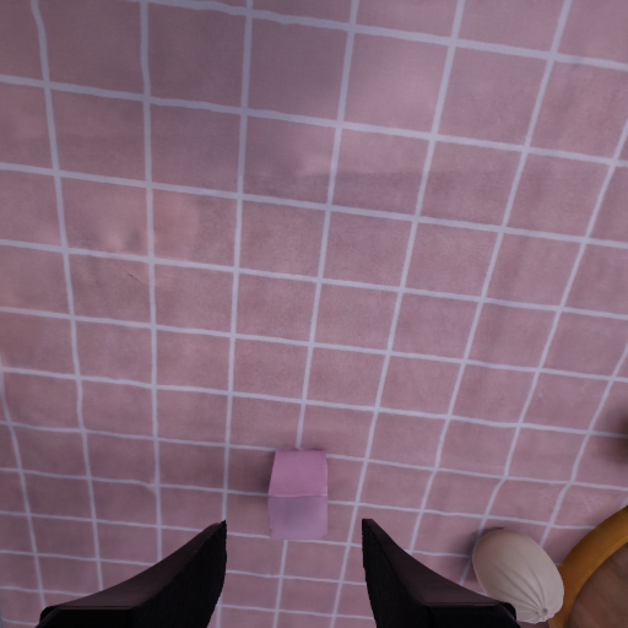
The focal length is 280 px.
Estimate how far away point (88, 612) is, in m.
0.062
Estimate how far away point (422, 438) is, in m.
0.184
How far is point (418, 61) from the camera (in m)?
0.130
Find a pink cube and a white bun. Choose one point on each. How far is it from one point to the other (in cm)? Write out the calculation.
Pink cube: pixel (297, 499), depth ≈ 15.3 cm
White bun: pixel (513, 556), depth ≈ 18.2 cm
Offset across the image ≈ 15.2 cm
Depth offset = 18.2 - 15.3 = 2.9 cm
Distance = √(offset across the image² + depth offset²) = √(15.2² + 2.9²) = 15.5 cm
